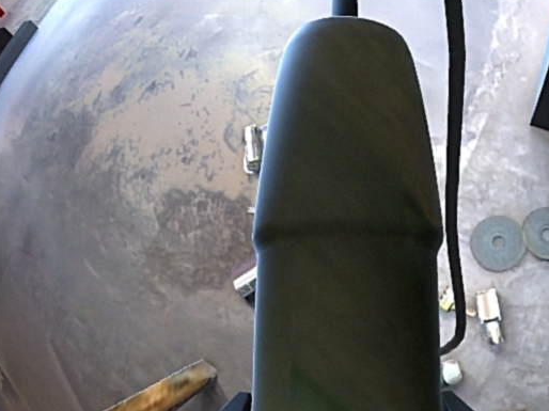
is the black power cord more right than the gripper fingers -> Yep.
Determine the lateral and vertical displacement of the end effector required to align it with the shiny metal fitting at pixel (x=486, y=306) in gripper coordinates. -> 7.4 inches to the right, then 6.3 inches down.
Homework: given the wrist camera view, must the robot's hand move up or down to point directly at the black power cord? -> Up.
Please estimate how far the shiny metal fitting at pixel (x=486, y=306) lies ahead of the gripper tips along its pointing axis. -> 12.3 inches.
